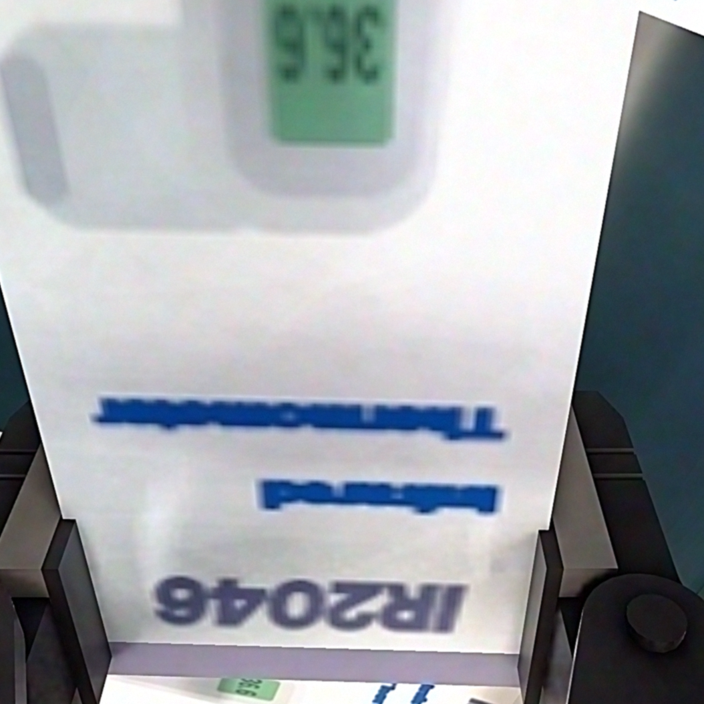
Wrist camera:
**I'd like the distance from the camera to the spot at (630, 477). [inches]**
Around 4.0 inches

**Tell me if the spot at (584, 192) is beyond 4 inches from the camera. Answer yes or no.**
No

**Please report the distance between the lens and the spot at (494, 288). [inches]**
Around 2.9 inches

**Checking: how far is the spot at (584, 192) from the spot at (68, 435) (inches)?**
Around 2.0 inches

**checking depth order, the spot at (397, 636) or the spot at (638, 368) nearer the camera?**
The spot at (397, 636)

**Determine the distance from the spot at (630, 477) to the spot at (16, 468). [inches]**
Around 2.6 inches

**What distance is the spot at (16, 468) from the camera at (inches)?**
Around 4.1 inches

